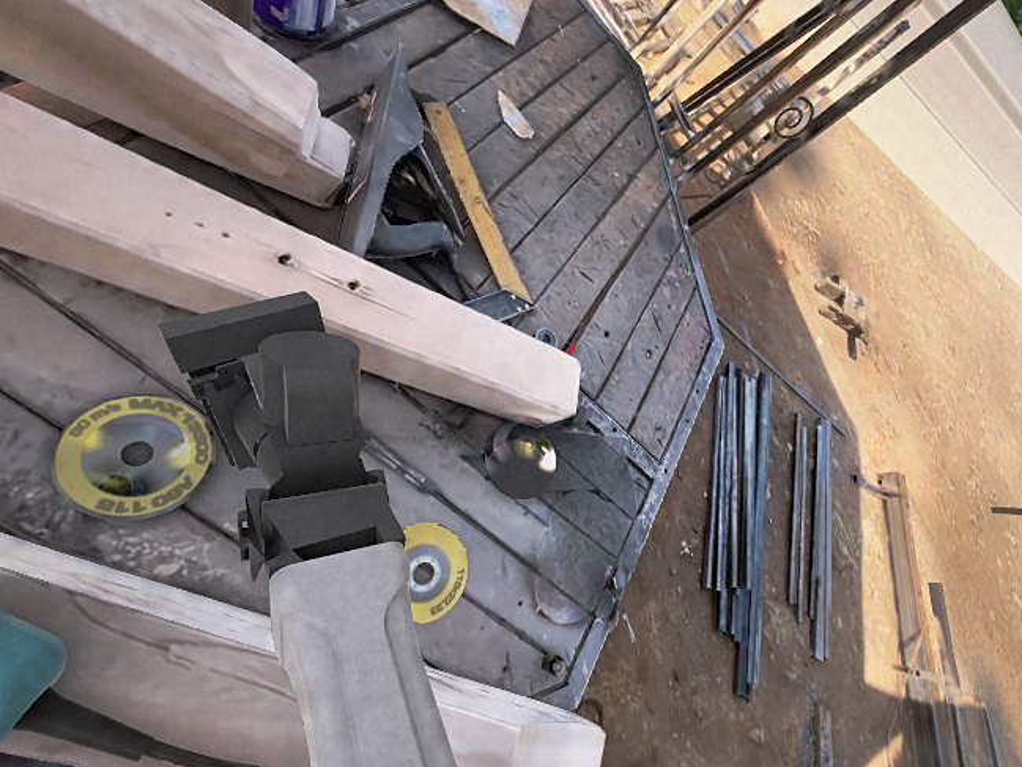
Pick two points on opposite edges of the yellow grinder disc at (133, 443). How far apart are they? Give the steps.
Physical size ≈ 10.9 cm
Opposite edges: (133, 393), (133, 519)
Size in the image = 519 - 393 = 126 px
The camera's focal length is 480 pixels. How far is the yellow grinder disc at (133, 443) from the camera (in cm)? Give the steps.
Depth = focal length · physical size / size in the image = 480 · 10.9 / 126 = 41.5 cm
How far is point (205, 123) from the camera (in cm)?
45.3
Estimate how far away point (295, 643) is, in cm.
21.0
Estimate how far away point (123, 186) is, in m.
0.356
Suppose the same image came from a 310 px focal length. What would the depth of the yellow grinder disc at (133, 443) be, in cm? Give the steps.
Depth = focal length · physical size / size in the image = 310 · 10.9 / 126 = 26.8 cm
